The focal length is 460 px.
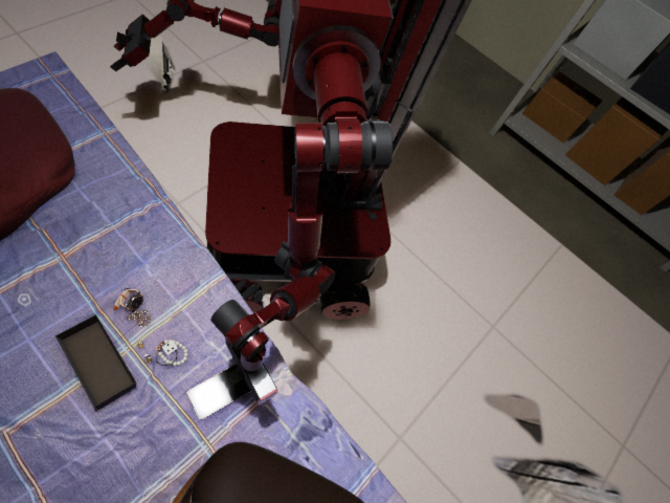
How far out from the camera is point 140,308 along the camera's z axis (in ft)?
3.842

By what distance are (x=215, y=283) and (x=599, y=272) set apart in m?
1.745

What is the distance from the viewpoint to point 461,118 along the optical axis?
8.011ft

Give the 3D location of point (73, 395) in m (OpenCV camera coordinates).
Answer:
(-0.607, 0.335, 1.044)

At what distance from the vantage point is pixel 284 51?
103.0cm

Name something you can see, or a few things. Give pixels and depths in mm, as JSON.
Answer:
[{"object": "black box", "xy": [97, 378], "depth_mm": 1069}]

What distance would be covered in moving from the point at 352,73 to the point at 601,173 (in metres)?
1.817

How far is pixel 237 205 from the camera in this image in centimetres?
147.7

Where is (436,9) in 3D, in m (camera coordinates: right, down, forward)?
(0.208, -0.501, 0.977)

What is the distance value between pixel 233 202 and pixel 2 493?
36.81 inches

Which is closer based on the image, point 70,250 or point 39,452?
point 39,452

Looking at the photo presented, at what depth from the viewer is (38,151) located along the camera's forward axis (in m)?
1.165

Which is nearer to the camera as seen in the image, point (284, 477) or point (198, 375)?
point (284, 477)

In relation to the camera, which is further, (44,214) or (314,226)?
(44,214)

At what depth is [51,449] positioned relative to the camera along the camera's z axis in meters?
0.976

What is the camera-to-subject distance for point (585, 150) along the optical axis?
2.221 m

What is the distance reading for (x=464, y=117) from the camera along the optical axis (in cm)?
245.1

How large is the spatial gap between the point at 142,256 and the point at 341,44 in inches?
29.84
